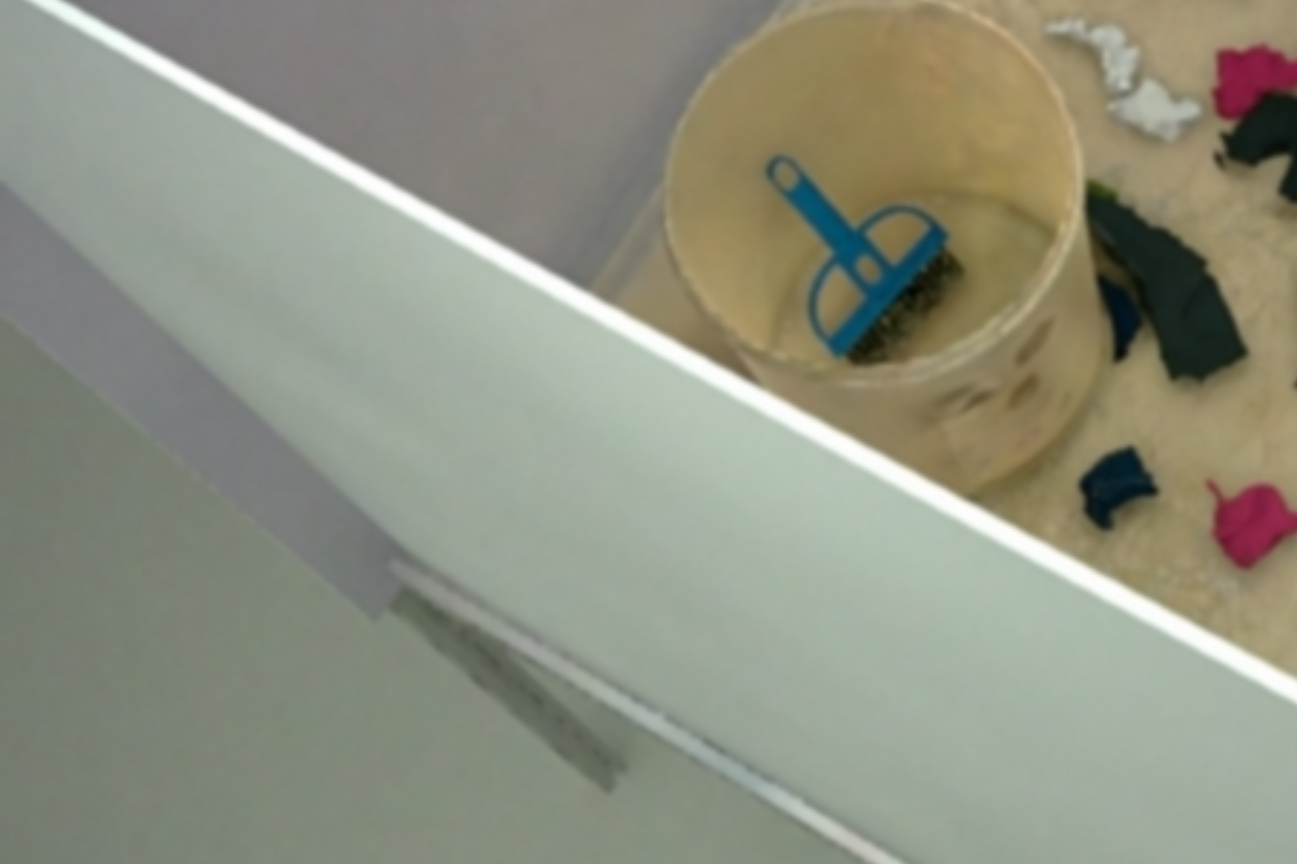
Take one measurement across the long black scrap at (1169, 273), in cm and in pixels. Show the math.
Actual size ≈ 4.9 cm
Opposite edges: (1135, 292), (1201, 256)
Size in pixels = √((1201 - 1135)² + (292 - 256)²) = 75 px
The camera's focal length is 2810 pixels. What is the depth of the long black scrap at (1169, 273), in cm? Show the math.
Distance from the camera = focal length · actual size / size in pixels = 2810 · 4.9 / 75 = 183.6 cm
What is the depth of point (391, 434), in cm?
131.8
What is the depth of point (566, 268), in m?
1.837
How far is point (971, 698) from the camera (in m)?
1.017
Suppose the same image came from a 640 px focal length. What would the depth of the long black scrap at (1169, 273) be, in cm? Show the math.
Distance from the camera = focal length · actual size / size in pixels = 640 · 4.9 / 75 = 41.8 cm
